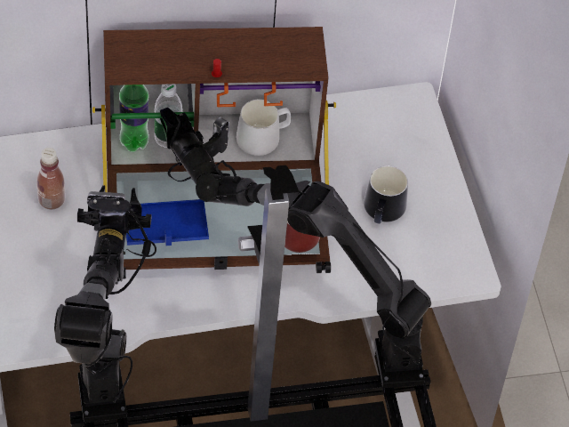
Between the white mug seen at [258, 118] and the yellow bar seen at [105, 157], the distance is 1.2 feet.
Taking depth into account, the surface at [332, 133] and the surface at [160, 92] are 1.3 feet apart.
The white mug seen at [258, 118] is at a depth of 13.8 feet.
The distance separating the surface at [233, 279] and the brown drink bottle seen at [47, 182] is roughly 1.5 feet.
